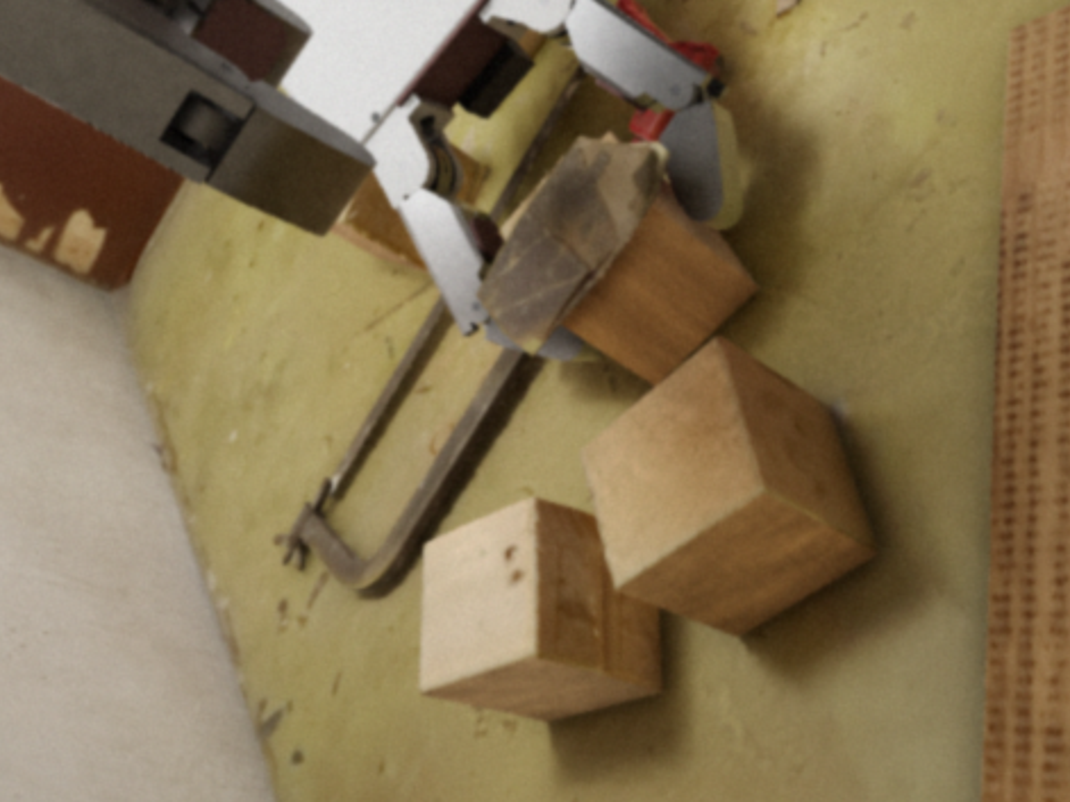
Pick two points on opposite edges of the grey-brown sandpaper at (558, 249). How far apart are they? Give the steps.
Real size ≈ 10.8 cm
Endpoints: (500, 329), (637, 143)
Size in pixels = √((637 - 500)² + (329 - 143)²) = 231 px
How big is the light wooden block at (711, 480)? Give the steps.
Real size ≈ 10.9 cm
Endpoints: (655, 386), (787, 608)
Size in pixels = √((787 - 655)² + (608 - 386)²) = 258 px
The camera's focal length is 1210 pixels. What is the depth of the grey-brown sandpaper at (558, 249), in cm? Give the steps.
Depth = focal length · real size / size in pixels = 1210 · 10.8 / 231 = 56.6 cm
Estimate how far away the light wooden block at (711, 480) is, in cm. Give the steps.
Depth = focal length · real size / size in pixels = 1210 · 10.9 / 258 = 51.1 cm
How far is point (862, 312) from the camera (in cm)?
53.8
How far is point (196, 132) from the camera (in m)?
0.400
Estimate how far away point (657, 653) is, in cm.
55.6
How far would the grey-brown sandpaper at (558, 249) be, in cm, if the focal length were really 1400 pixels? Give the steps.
Depth = focal length · real size / size in pixels = 1400 · 10.8 / 231 = 65.5 cm
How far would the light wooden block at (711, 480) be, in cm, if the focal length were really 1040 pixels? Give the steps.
Depth = focal length · real size / size in pixels = 1040 · 10.9 / 258 = 43.9 cm
